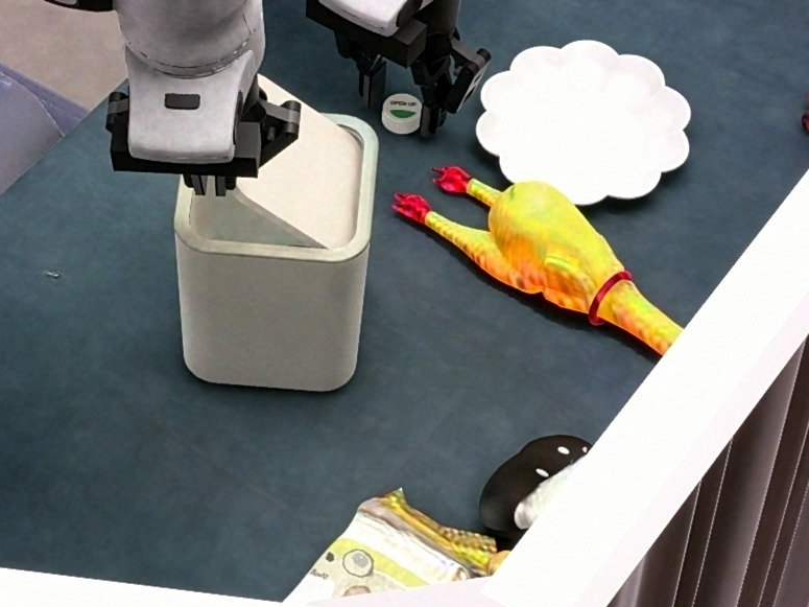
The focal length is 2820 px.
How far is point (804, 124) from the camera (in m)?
2.246
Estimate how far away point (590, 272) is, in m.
2.094
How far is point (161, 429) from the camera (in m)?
2.054
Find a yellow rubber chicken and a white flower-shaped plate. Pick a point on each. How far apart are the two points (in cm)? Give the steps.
Yellow rubber chicken: at (547, 258), depth ≈ 209.7 cm
White flower-shaped plate: at (632, 133), depth ≈ 224.2 cm
Offset in the image plane ≈ 13.0 cm
Depth offset = 224.2 - 209.7 = 14.5 cm
Straight-line distance = √(offset in the image plane² + depth offset²) = √(13.0² + 14.5²) = 19.5 cm
